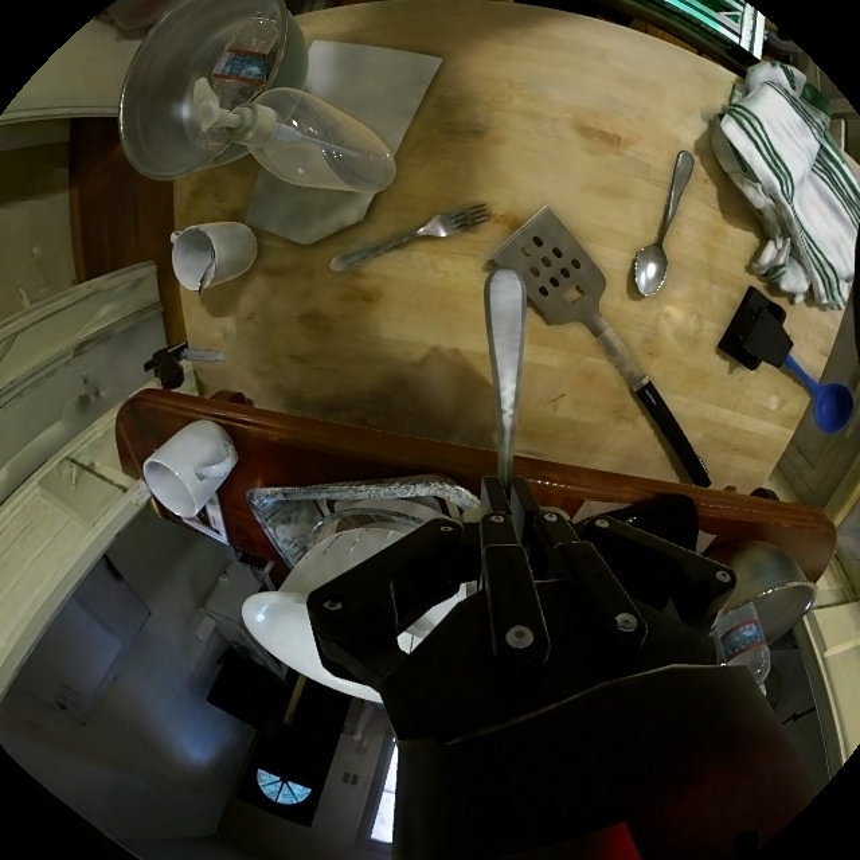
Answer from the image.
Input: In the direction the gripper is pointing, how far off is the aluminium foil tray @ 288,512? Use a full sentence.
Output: The remaining forward travel before the fingers are even with the aluminium foil tray @ 288,512 is 205 mm.
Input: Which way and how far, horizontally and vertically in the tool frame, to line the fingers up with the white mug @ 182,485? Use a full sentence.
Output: The in-plane displacement from the gripper axis to the white mug @ 182,485 amounts to 339 mm left and 96 mm down.
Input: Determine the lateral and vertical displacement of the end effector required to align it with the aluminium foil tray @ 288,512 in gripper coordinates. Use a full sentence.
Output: To center the aluminium foil tray @ 288,512 on the tool axis, the gripper moves 205 mm left and 134 mm down.
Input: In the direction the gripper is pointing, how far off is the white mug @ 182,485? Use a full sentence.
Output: The remaining forward travel before the fingers are even with the white mug @ 182,485 is 181 mm.
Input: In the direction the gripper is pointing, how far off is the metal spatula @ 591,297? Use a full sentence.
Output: The remaining forward travel before the fingers are even with the metal spatula @ 591,297 is 265 mm.
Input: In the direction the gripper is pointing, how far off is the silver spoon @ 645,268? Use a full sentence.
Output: The remaining forward travel before the fingers are even with the silver spoon @ 645,268 is 242 mm.
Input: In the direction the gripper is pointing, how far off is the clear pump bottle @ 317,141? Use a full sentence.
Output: The remaining forward travel before the fingers are even with the clear pump bottle @ 317,141 is 89 mm.
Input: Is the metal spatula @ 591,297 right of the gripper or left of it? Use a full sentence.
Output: From the hand's current position, the metal spatula @ 591,297 is to the right.
